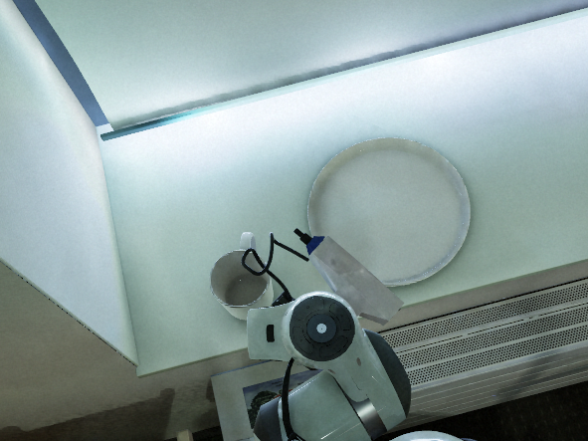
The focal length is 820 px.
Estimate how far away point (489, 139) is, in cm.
138.4
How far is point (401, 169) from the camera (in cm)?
137.1
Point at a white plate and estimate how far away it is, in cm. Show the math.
Position in the image: (386, 211)
Edge pixels: (327, 163), (458, 250)
Span in the image = √((458 - 327)² + (250 - 163)²) = 157 px
True span ≈ 26.3 cm
Depth = focal length × true span / span in the image = 820 × 26.3 / 157 = 137.4 cm
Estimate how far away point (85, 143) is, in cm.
133.2
